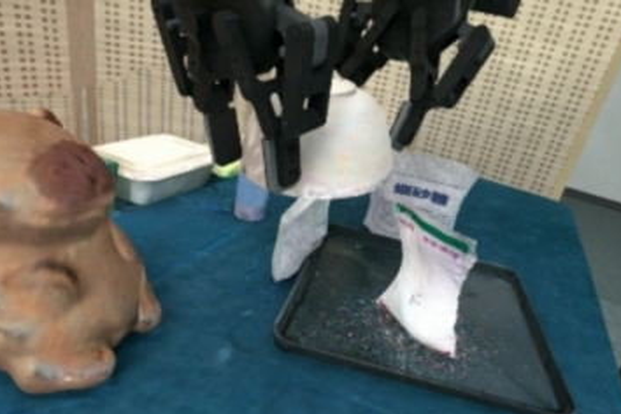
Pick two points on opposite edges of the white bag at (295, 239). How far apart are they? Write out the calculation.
Actual size ≈ 5.0 cm
Opposite edges: (277, 235), (319, 244)
Apparent size = √((319 - 277)² + (244 - 235)²) = 43 px
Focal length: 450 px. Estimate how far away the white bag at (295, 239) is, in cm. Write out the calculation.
Distance = focal length × actual size / apparent size = 450 × 5.0 / 43 = 52.3 cm
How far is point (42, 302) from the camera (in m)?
0.303
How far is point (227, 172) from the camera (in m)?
0.768
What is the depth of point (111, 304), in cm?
33.9
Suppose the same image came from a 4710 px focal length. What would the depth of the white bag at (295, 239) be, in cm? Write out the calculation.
Distance = focal length × actual size / apparent size = 4710 × 5.0 / 43 = 547.7 cm
